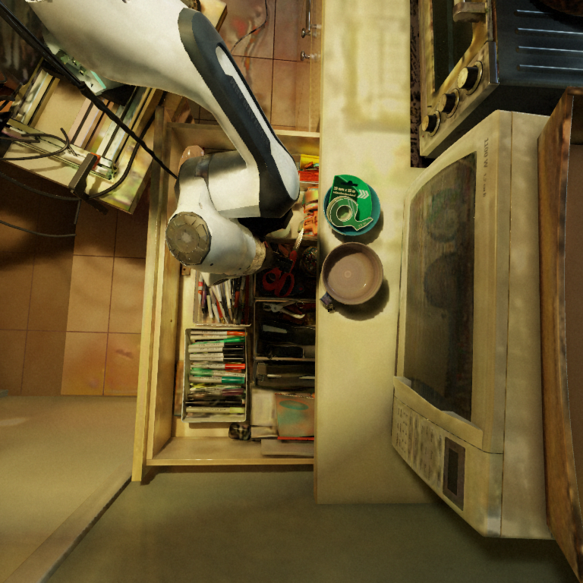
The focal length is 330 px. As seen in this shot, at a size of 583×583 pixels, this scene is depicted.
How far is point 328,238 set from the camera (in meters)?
0.70

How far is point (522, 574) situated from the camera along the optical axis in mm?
483

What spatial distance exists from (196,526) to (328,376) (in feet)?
1.14

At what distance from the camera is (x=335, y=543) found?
538mm

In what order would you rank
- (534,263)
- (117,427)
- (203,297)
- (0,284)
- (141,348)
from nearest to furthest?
(534,263), (141,348), (203,297), (117,427), (0,284)

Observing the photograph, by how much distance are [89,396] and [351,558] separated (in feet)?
4.68

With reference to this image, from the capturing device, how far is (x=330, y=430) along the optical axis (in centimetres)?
66.5

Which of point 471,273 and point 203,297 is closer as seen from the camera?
point 471,273

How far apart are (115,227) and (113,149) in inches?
35.11

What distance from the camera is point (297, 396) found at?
77.9 cm

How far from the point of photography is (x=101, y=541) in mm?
524

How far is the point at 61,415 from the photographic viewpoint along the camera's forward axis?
1.22 meters

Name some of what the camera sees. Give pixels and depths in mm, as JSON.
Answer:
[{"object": "round container", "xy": [345, 278], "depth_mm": 654}, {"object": "microwave", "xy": [490, 196], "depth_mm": 413}, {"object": "red scissors", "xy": [275, 285], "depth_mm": 845}]

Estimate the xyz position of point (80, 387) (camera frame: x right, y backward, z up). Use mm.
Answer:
(-964, -1507, -439)

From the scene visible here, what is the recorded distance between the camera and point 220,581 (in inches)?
17.83

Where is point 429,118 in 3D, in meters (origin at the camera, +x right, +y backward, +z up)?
(0.259, -0.619, 0.324)

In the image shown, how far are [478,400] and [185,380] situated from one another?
63.6 centimetres

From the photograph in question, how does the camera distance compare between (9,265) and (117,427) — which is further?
(9,265)
